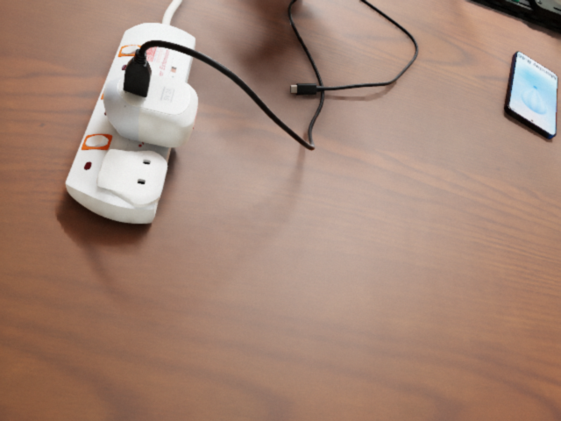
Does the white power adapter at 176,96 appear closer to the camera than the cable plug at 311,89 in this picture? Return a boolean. true
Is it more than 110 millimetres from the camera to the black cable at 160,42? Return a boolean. true
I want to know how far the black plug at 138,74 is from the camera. around 270 millimetres
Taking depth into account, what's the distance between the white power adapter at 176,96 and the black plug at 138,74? around 35 millimetres
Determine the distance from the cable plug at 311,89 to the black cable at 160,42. around 214 millimetres
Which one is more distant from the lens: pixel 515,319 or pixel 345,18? pixel 345,18
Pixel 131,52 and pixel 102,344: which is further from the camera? pixel 131,52
